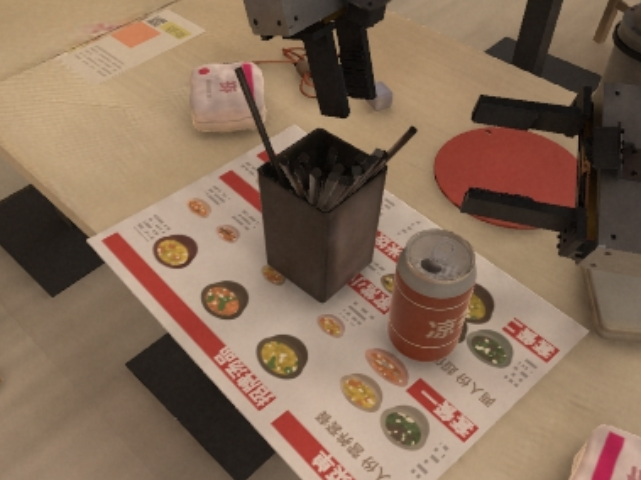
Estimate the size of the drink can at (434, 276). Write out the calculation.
Actual size ~ 12.2 cm
Edges: (414, 359), (446, 230)
Size in the image = sqrt((446 - 414)**2 + (359 - 230)**2) = 133 px
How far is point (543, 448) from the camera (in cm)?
56.5
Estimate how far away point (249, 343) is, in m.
0.64
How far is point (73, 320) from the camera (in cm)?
159.1
